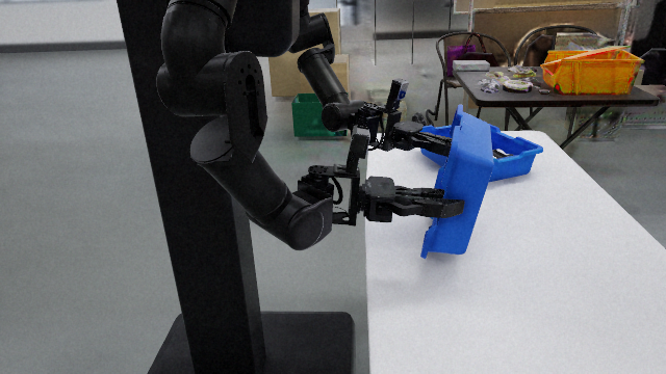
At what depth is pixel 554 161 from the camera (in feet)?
4.630

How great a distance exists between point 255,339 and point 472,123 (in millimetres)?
775

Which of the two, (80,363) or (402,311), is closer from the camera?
(402,311)

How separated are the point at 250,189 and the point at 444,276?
0.429m

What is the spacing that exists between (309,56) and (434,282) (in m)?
0.707

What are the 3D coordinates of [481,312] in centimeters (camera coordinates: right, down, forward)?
(25.0, 21.1, 82.5)

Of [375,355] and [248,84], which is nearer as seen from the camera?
[248,84]

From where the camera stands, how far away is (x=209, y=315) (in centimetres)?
119.6

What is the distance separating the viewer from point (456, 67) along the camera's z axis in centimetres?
263.9

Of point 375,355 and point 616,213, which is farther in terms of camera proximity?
point 616,213

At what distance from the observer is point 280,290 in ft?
7.156

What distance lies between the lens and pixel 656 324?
78.0 cm

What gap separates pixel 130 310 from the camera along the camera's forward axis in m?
2.098

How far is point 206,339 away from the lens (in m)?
1.228

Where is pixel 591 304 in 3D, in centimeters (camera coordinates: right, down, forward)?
(43.8, 20.0, 83.0)

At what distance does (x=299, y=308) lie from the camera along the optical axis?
2062mm

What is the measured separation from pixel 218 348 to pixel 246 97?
843 mm
